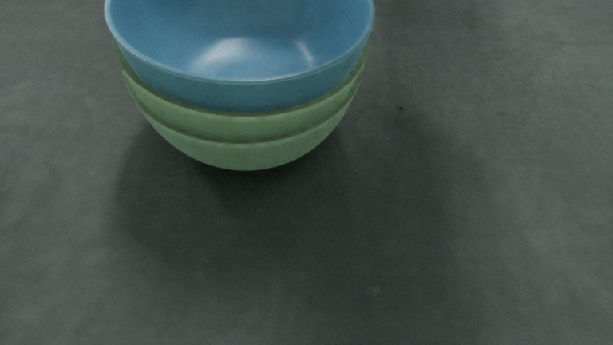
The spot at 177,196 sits 10.6 inches from the camera.
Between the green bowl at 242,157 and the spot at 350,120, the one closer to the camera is the green bowl at 242,157.
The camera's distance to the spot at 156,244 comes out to 9.8 inches.
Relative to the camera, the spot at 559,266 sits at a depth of 10.0 inches.
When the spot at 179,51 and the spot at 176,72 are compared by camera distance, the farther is the spot at 179,51.
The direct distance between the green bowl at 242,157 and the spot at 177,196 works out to 2.3 inches.
